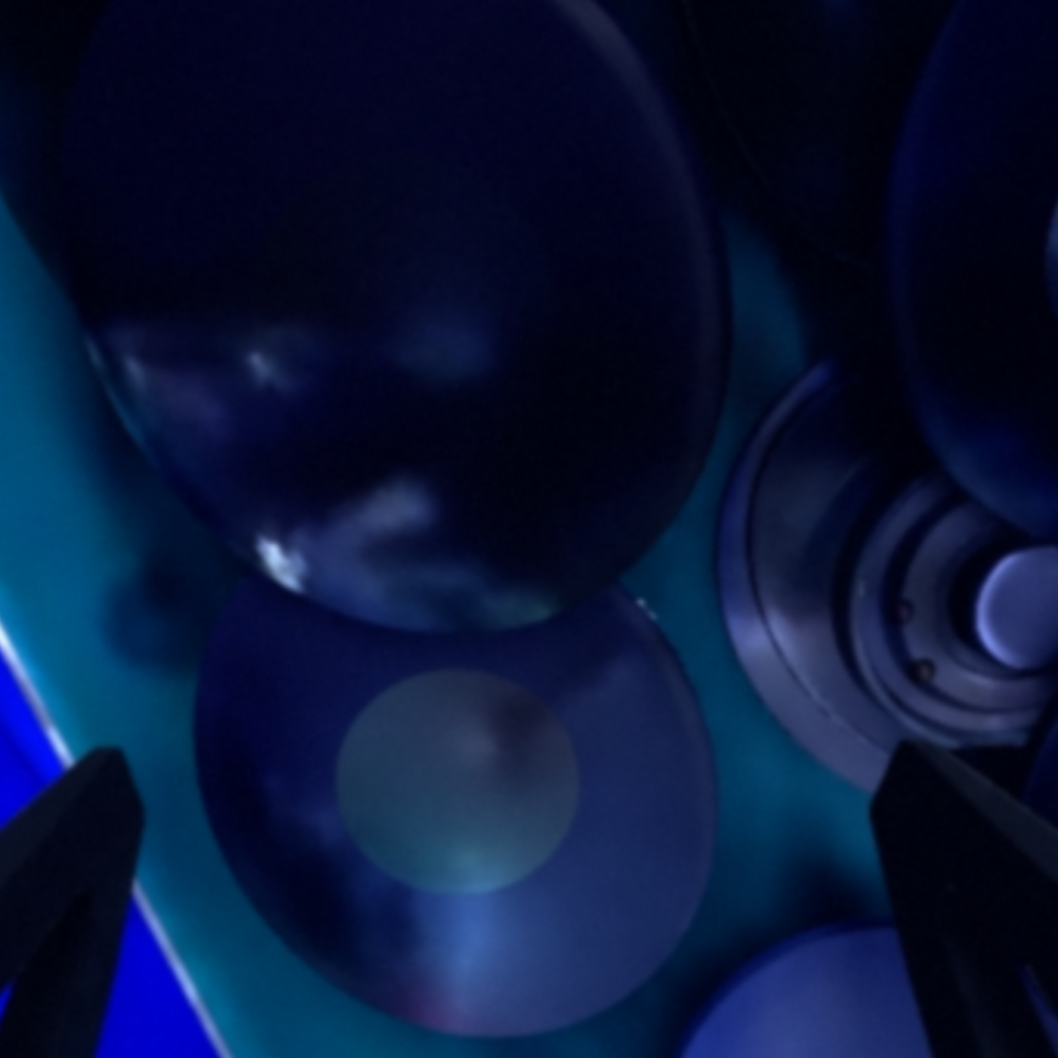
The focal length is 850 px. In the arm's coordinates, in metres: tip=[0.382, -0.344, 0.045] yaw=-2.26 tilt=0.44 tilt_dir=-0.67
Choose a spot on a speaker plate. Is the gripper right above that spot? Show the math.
Speaker plate: at (378, 830)
Spot straight below the gripper: (499, 729)
Offset right in the image ≈ -0.017 m
Offset up in the image ≈ -0.015 m
Image right, in the arm's axes = (cos(yaw), sin(yaw)) = (cos(-2.26), sin(-2.26)) = (-0.636, -0.772)
Image up, in the arm's axes = (-sin(yaw), cos(yaw)) = (0.772, -0.636)
Move = offset right × image right + offset up × image up = -0.017 × (-0.636, -0.772) + (-0.015) × (0.772, -0.636) = (-0.001, 0.023) m
New position = tip + move = (0.382, -0.344) + (-0.001, 0.023) = (0.381, -0.321) m
Length of the move = √((-0.001)² + 0.023²) = 0.023 m
Lined up (within 0.02 m)? 0.023 ≥ 0.02, so no
